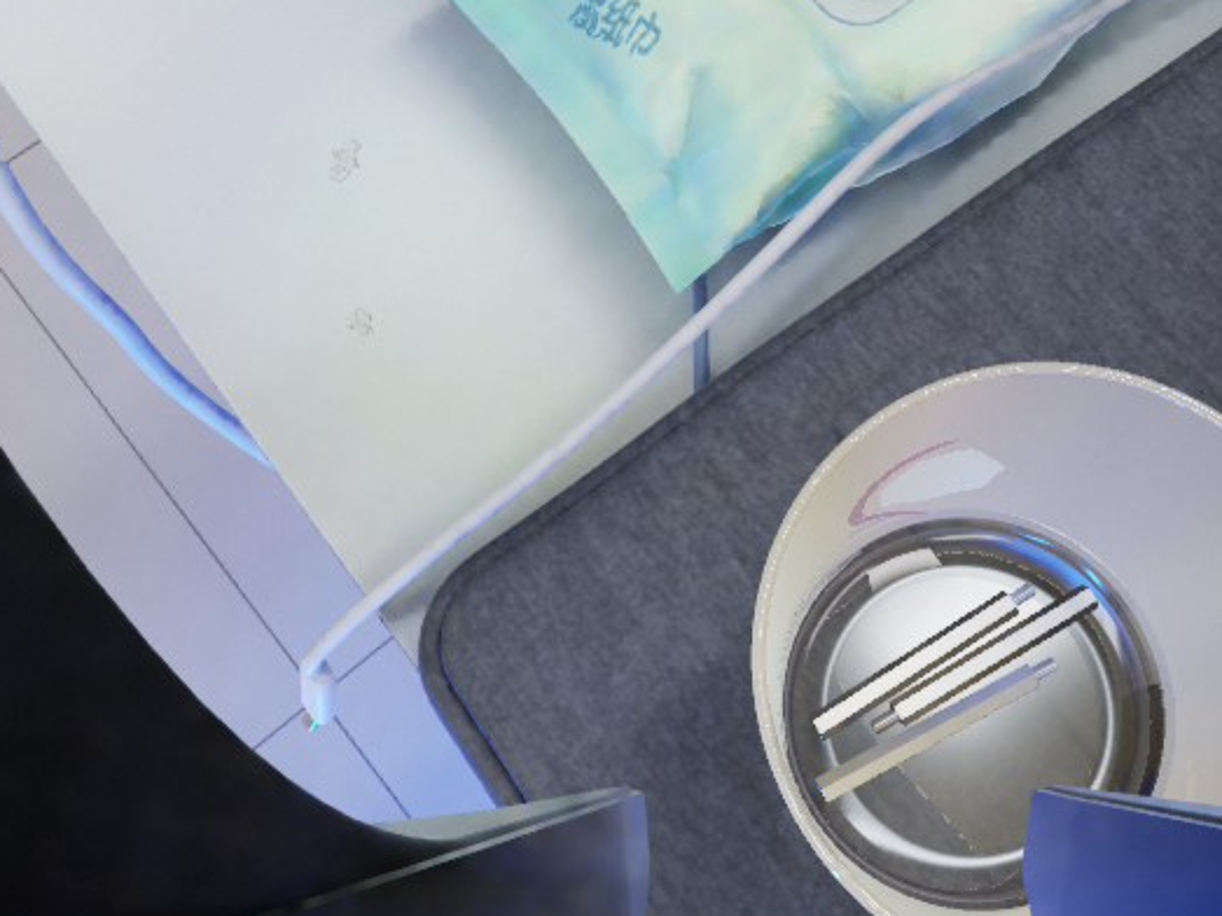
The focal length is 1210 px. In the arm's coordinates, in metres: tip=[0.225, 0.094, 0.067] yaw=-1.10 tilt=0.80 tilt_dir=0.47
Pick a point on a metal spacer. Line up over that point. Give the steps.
Metal spacer: pixel (942, 653)
Where the gripper would land: (814, 819)
Error right in the image: about 0.027 m
Error up in the image: about 0.030 m
Image right, in the arm's axes = (cos(yaw), sin(yaw)) = (cos(-1.10), sin(-1.10)) = (0.454, -0.891)
Image up, in the arm's axes = (-sin(yaw), cos(yaw)) = (0.891, 0.454)
Move = error right * image right + error up * image up = 0.027 * (0.454, -0.891) + 0.030 * (0.891, 0.454) = (0.039, -0.010) m
Target = tip + move = (0.225, 0.094) + (0.039, -0.010) = (0.264, 0.084) m
Distance to move = sqrt(0.039^2 + (-0.010)^2) = 0.040 m
Lined up before the move (within 0.02 m)? 0.040 >= 0.02, so no
